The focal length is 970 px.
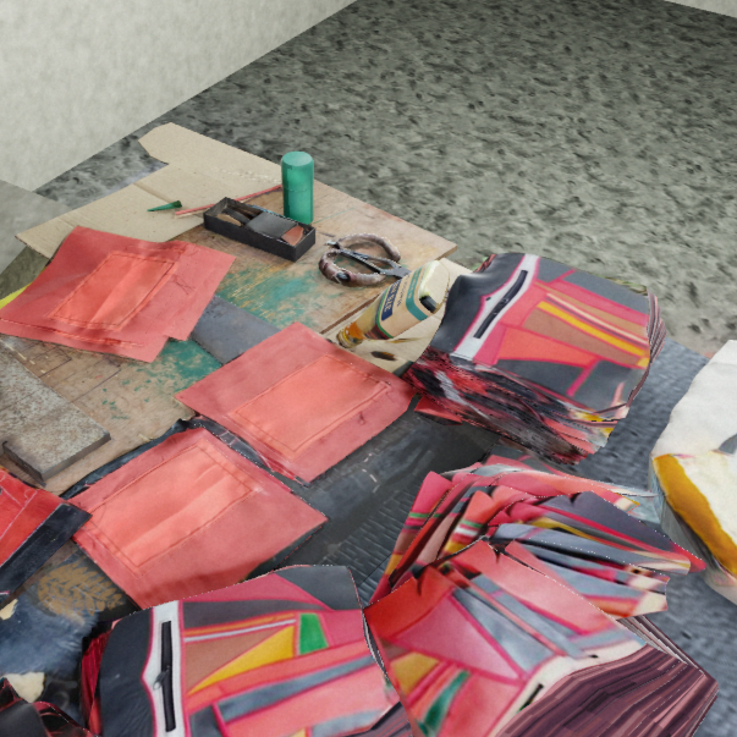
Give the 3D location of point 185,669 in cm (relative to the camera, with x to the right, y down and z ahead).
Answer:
(-16.5, 27.0, 87.4)

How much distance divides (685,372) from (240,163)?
87.6 centimetres

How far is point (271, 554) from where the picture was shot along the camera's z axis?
1062 millimetres

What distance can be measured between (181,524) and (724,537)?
59.3 centimetres

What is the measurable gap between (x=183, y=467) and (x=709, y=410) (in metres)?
0.637

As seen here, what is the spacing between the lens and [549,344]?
3.720 feet

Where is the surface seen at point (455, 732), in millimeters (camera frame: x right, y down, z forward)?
(73, 308, 812)

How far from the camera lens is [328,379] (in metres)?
1.276

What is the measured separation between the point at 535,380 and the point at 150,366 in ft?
1.727

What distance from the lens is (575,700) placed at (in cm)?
81.0

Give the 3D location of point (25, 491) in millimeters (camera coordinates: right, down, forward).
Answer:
(-392, 141, 1123)

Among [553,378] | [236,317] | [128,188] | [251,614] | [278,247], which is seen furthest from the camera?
[128,188]

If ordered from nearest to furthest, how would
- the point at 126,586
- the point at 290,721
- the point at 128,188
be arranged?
the point at 290,721 < the point at 126,586 < the point at 128,188

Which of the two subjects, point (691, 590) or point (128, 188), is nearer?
point (691, 590)

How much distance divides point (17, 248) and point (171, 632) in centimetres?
213.7

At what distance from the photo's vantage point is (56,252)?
4.943 ft

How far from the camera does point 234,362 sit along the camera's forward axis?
1.317 meters

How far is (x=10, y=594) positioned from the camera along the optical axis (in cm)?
101.4

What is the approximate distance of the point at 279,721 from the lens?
2.659ft

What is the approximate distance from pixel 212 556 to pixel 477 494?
29.9 centimetres

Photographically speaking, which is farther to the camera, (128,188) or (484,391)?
(128,188)

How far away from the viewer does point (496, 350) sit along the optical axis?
45.34 inches

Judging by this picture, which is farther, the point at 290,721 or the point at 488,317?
the point at 488,317
